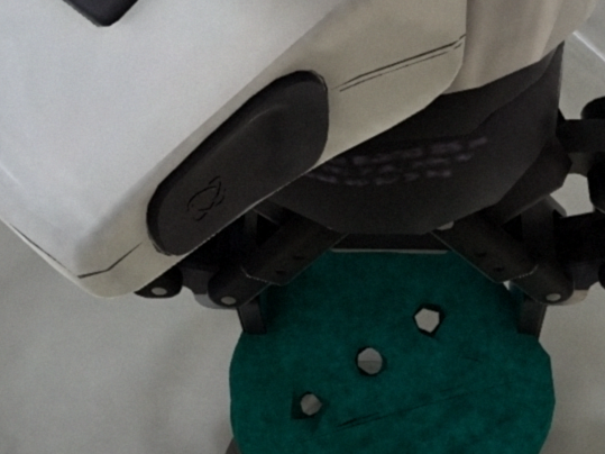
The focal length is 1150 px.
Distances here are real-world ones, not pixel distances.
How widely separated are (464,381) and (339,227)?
0.117 m

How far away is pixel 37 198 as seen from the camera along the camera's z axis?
0.159 metres

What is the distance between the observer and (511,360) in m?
0.337

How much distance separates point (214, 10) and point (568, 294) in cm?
17.9

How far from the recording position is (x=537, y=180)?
26.4cm

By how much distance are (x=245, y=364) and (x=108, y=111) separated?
19.2 cm

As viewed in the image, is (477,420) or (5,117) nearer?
(5,117)

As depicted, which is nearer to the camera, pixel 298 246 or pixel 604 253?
pixel 298 246

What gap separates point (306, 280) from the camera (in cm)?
34.3

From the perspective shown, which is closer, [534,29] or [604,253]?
[534,29]

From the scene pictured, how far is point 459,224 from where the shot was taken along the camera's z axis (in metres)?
0.271

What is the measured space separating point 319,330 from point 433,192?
124mm

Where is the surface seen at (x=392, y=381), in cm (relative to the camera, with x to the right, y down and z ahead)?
(2.6, 4.5, 33.8)

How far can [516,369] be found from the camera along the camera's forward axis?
335mm

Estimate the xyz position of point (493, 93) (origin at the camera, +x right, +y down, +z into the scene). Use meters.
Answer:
(0.034, -0.024, 0.205)

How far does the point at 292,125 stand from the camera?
16.7 cm

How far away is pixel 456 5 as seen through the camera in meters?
0.163
